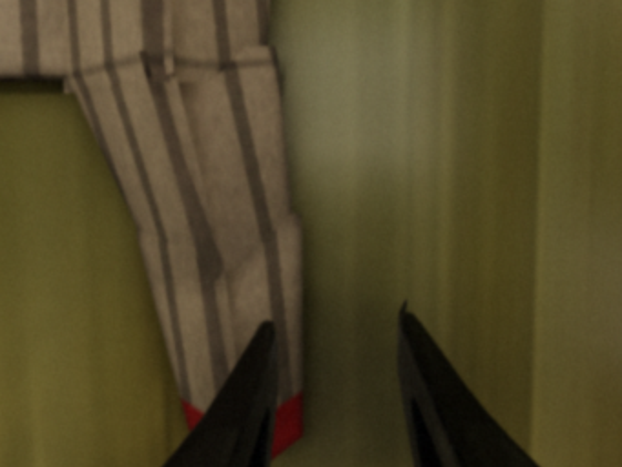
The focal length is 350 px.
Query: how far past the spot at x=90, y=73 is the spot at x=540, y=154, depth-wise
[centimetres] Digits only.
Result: 2.3
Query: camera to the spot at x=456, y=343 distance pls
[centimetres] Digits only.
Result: 17.0
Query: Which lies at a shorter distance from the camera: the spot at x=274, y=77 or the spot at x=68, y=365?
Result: spot at x=274, y=77
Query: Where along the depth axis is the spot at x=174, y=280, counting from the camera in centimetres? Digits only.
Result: 15.3
